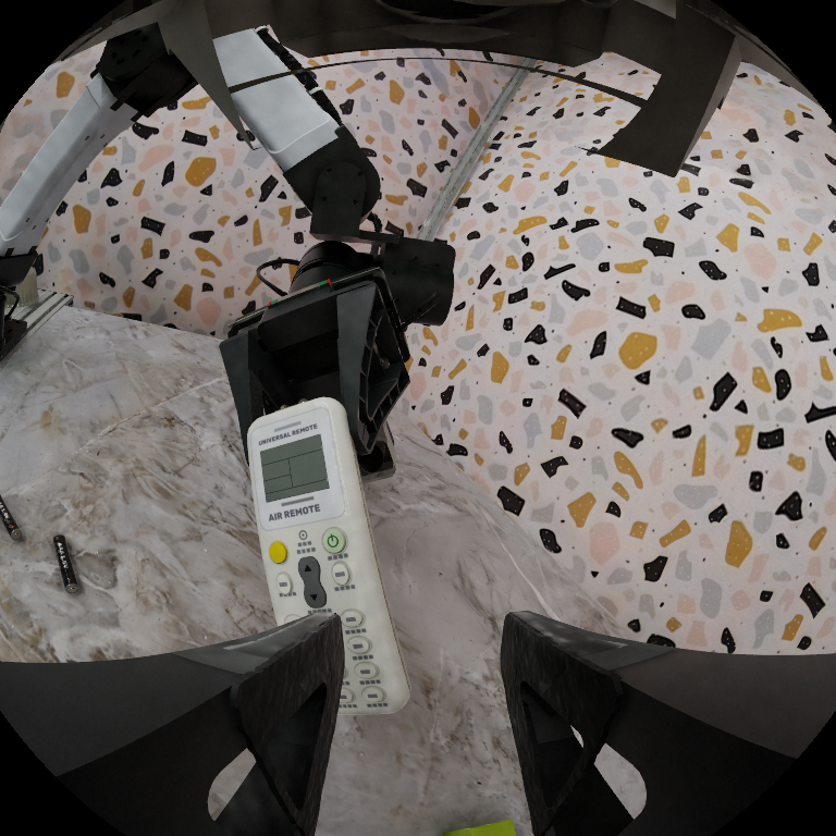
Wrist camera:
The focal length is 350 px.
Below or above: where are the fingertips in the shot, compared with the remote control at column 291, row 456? Below.
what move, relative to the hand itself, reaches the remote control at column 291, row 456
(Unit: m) Left: 0.052m, up: 0.035m, forward: 0.061m.
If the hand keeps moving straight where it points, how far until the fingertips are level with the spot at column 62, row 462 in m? Roughly 0.116m.
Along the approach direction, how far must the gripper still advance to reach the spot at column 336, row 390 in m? Roughly 0.147m.
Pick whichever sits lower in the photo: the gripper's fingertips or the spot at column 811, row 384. The gripper's fingertips.
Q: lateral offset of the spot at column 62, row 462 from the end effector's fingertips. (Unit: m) Left: 0.306m.
